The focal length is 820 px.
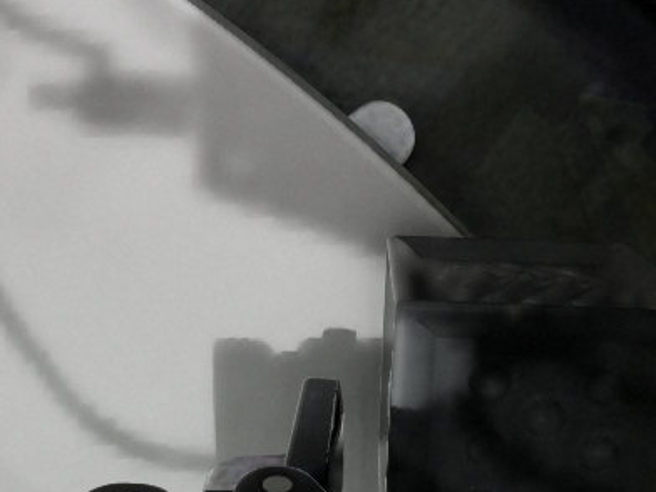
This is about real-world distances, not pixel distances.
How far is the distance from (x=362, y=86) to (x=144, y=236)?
74.0 cm

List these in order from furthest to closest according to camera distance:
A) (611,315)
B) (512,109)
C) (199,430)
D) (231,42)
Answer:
(512,109) > (199,430) > (231,42) > (611,315)

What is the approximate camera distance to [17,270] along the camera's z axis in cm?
19.8

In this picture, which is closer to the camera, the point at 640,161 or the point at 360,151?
the point at 360,151

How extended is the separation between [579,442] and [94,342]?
0.383 feet

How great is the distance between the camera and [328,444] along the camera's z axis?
12.9 centimetres

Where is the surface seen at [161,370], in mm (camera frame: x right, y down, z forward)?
(-41, 31, 203)

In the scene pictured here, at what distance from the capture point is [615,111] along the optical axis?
2.968 ft

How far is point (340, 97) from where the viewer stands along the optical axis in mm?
914

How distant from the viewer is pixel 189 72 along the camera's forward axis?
7.31 inches

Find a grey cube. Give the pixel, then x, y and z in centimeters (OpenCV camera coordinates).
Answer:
(549, 405), at (3.9, 2.8, 14.6)

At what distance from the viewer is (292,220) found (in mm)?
193

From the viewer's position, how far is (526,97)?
0.905 meters

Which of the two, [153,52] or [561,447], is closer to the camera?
[561,447]

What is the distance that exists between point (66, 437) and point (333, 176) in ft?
0.316

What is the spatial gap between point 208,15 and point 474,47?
754mm

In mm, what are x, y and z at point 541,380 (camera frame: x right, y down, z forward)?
(38, 24, 146)

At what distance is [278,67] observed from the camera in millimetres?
187
